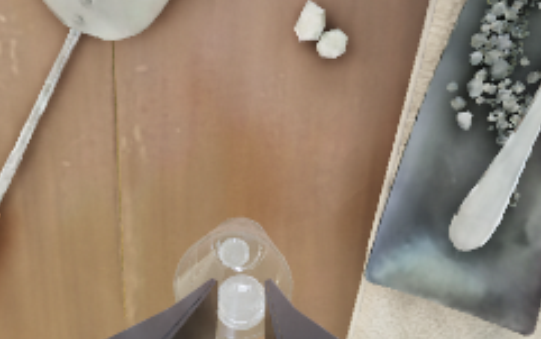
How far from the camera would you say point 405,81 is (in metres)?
0.204

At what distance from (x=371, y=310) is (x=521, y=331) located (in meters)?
0.078

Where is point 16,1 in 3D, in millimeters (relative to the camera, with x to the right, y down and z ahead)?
(-143, -93, 190)

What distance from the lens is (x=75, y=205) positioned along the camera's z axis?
0.663 feet

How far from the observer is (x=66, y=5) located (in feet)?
0.595

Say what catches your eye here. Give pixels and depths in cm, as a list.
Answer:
- glass bead [243, 304]: 11.2 cm
- spatula [79, 5]: 18.2 cm
- dark tray [420, 212]: 18.7 cm

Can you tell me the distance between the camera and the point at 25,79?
194 mm

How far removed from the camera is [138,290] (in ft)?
0.686

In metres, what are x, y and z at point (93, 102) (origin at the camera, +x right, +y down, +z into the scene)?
(-0.105, -0.038, 0.197)

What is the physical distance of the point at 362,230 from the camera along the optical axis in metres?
0.212

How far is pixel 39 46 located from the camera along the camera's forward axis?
0.192m

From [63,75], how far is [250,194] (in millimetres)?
129

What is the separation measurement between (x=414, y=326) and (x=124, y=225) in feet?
0.637

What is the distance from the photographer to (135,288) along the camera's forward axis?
20.9 cm

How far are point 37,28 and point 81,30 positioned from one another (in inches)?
1.10
